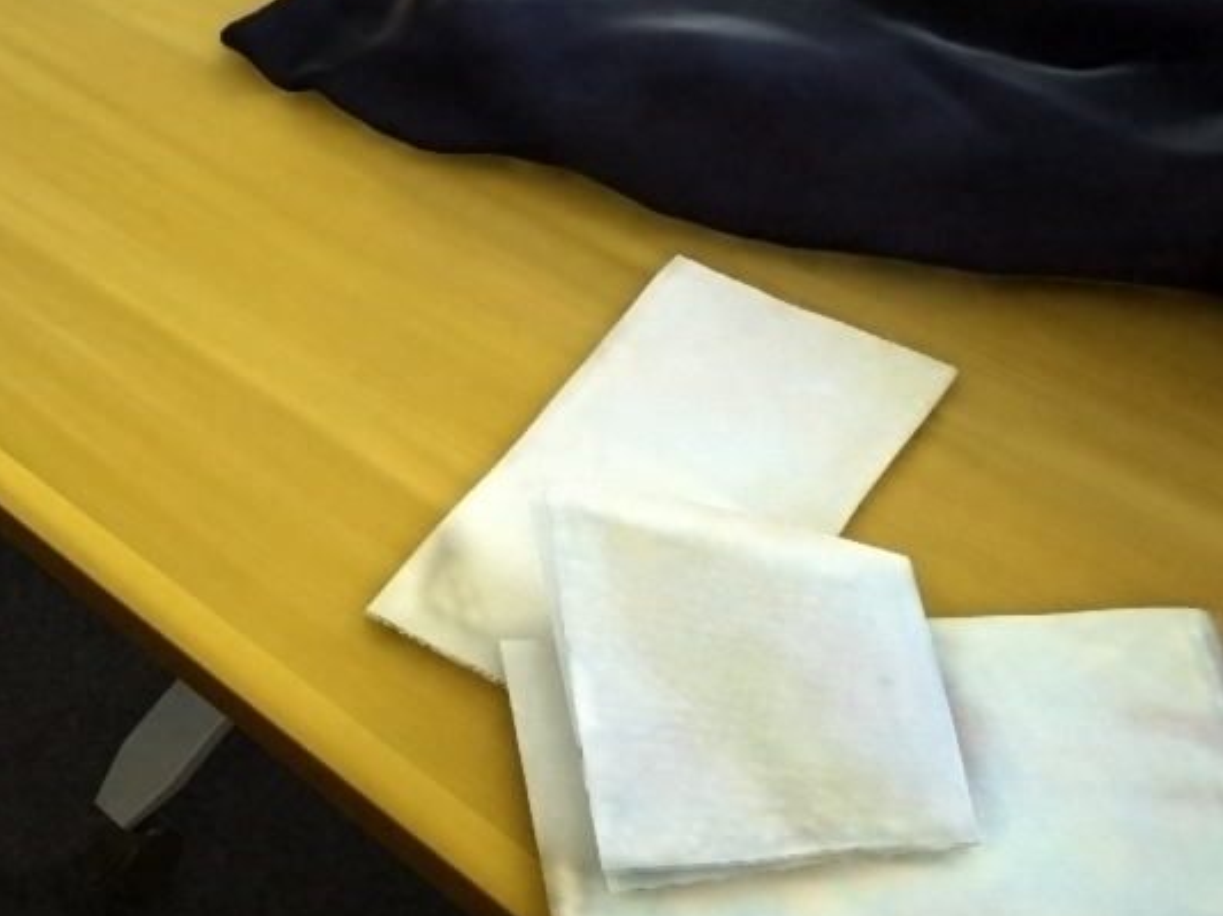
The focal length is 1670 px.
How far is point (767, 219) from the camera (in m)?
0.640
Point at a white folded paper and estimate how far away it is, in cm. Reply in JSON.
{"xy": [696, 747], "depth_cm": 46.9}
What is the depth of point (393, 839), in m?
0.519
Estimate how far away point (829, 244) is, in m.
0.633
